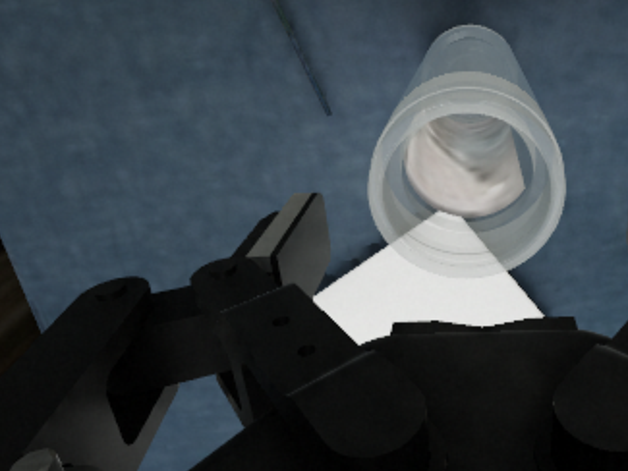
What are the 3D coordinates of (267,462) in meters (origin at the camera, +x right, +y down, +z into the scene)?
(-0.003, 0.027, 0.071)

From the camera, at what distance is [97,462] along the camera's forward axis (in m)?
0.096

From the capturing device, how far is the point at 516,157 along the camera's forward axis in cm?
21.3

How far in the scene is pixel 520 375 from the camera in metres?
0.072

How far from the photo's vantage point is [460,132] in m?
0.286

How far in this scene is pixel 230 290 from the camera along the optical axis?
0.107 metres

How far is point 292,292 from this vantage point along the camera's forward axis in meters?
0.093

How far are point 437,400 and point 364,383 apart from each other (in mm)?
13

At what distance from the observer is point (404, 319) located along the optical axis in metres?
0.406

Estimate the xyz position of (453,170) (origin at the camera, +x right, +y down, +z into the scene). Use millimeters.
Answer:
(68, -30, 235)

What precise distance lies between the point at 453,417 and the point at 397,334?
0.80 inches

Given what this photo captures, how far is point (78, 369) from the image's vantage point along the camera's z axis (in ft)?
0.311

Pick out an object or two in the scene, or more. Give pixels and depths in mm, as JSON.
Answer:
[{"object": "clear cylinder", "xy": [447, 83], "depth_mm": 159}]

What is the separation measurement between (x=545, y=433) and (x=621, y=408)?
0.011 metres

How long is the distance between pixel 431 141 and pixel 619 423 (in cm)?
21.3
